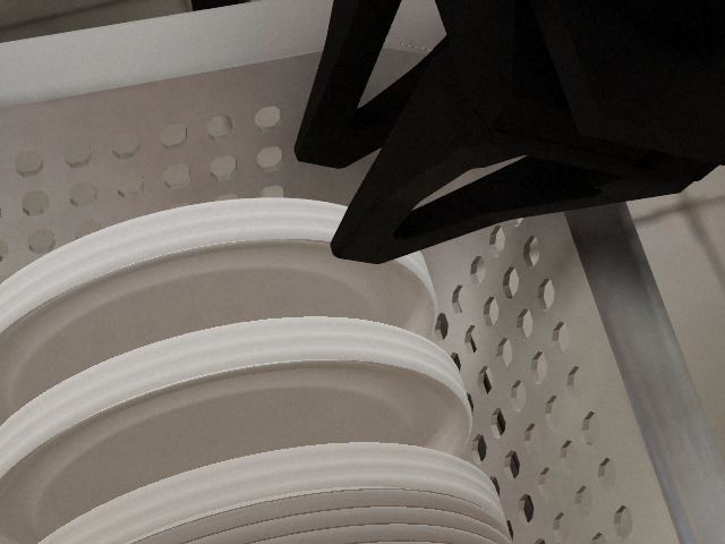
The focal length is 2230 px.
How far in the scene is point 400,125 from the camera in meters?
0.453

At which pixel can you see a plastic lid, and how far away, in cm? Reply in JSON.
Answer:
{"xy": [390, 515], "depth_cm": 47.0}

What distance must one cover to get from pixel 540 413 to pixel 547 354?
0.015 metres

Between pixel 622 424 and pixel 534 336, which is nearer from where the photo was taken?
pixel 622 424

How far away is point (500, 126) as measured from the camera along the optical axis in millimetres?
427

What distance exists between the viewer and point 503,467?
55.1 cm

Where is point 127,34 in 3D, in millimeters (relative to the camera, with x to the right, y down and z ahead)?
(-56, -57, 531)

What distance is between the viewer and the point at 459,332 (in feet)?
1.870

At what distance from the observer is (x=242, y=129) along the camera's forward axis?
0.546 m

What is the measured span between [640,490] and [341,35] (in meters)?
0.119

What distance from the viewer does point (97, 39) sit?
530 mm

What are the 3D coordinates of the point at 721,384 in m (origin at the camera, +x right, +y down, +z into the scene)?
(0.254, 0.080, 1.578)

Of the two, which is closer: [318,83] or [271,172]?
[318,83]

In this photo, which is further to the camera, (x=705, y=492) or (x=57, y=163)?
(x=57, y=163)

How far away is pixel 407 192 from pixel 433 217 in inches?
1.09

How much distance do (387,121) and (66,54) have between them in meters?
0.082

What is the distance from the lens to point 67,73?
52.4 cm

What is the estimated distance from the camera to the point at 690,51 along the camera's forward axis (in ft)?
1.415
